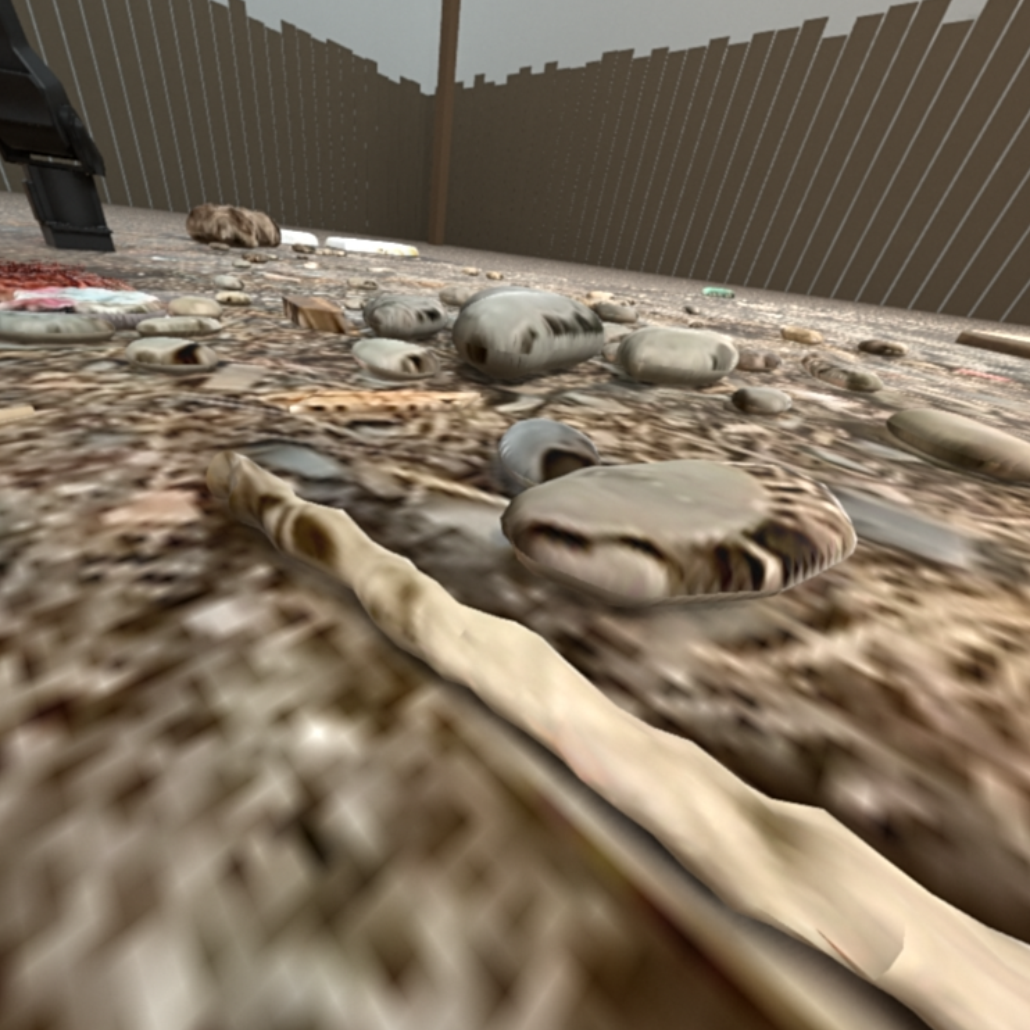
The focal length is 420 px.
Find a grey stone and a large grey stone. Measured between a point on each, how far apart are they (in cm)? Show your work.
Grey stone: at (716, 353), depth ~ 26.3 cm
Large grey stone: at (542, 331), depth ~ 21.9 cm
Difference across the image ~ 11.7 cm
Depth difference = 26.3 - 21.9 = 4.4 cm
Total distance = sqrt(difference across the image**2 + depth difference**2) = sqrt(11.7**2 + 4.4**2) = 12.5 cm
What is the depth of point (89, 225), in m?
0.539
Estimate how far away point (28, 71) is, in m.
0.439
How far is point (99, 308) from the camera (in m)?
0.231
